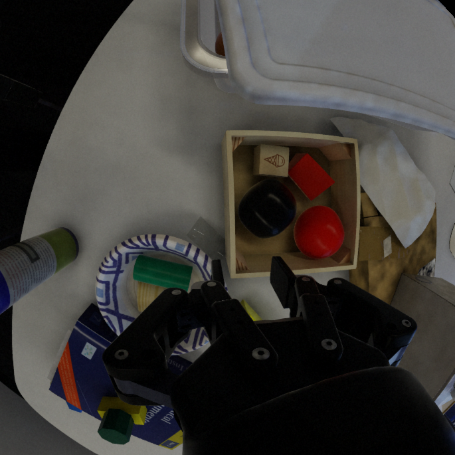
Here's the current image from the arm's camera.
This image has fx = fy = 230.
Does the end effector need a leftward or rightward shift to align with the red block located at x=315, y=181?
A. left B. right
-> B
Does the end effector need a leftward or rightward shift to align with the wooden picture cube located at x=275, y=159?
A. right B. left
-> A
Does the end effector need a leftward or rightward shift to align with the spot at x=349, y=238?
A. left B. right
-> B
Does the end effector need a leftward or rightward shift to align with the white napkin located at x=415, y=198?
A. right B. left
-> A
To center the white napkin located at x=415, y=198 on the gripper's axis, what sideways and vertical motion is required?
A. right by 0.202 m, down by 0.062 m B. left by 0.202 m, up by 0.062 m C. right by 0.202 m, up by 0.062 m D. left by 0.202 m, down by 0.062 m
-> C
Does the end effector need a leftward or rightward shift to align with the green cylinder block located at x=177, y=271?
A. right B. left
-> B
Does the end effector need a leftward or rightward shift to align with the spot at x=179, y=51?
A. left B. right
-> A
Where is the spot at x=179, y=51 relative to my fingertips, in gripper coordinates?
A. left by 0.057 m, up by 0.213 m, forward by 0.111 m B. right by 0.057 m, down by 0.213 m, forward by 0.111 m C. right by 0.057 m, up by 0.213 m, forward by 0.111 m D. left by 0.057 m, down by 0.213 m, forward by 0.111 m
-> A
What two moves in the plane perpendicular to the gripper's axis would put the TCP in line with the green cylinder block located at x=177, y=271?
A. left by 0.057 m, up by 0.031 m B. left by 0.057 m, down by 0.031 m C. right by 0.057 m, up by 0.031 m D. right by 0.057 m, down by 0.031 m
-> B
